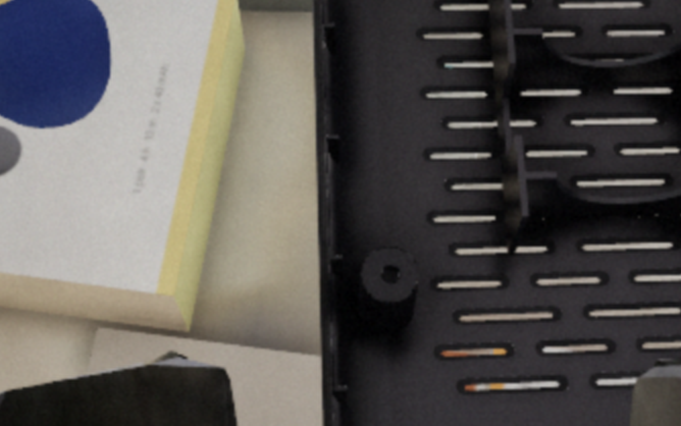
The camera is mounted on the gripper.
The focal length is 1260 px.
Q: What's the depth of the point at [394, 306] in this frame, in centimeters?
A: Somewhere near 19.4 cm.
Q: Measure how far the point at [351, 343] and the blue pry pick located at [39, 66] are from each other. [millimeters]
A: About 75 mm, straight-line.
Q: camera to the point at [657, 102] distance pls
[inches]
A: About 8.8 in from the camera.
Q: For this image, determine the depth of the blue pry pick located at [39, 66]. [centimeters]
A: Estimated at 22.7 cm.
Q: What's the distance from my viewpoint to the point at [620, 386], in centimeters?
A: Estimated at 20.6 cm.
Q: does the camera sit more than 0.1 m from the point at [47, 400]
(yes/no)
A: no
